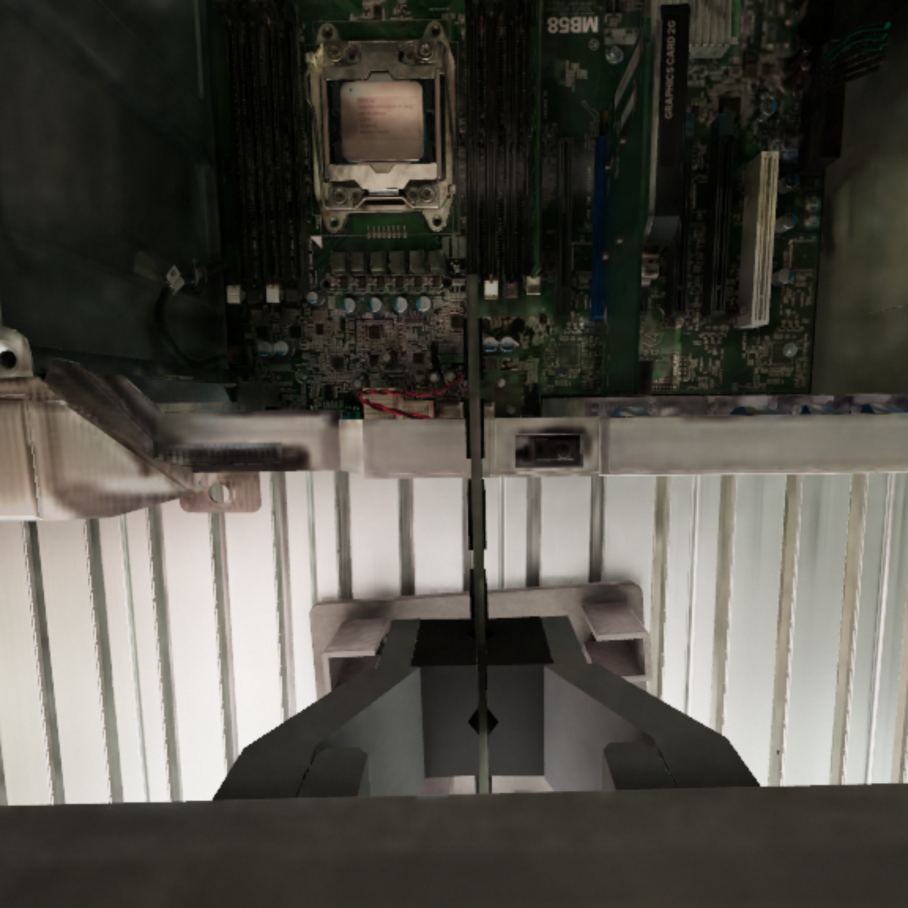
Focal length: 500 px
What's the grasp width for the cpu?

Roughly 4.4 centimeters.

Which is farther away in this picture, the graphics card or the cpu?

Probably the cpu.

